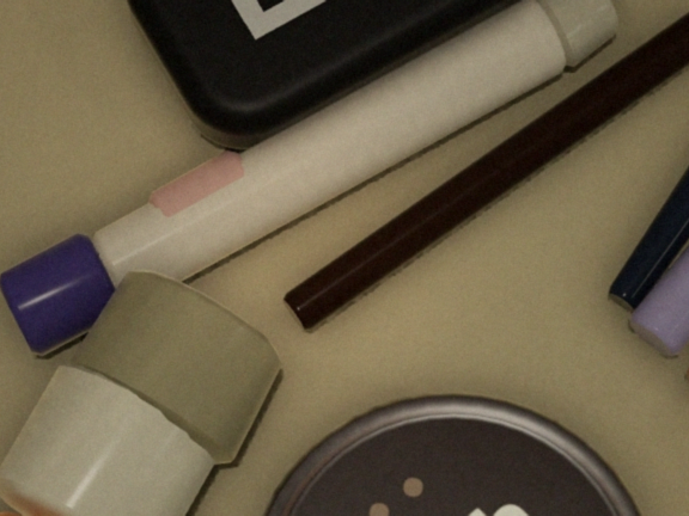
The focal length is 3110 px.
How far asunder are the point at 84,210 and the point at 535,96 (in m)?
0.084

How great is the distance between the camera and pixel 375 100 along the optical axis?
55.0 centimetres

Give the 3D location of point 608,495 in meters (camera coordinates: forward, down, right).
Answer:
(0.525, 0.040, 0.044)

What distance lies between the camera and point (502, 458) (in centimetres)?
52.7

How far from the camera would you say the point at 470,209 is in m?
0.554

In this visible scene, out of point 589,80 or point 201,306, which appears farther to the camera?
point 589,80

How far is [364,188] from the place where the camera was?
56.2cm

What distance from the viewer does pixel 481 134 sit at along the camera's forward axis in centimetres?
56.4

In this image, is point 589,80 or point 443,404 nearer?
point 443,404

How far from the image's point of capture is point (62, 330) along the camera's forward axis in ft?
1.784

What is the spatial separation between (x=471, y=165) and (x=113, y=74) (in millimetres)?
68

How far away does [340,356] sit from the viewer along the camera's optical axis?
21.83 inches

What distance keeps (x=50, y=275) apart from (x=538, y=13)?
3.88 inches

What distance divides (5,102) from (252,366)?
0.248 ft

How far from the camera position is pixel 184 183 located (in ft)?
1.798

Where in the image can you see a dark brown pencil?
(659, 65)

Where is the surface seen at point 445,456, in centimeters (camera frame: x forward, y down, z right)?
(52.7, 3.4, 1.7)
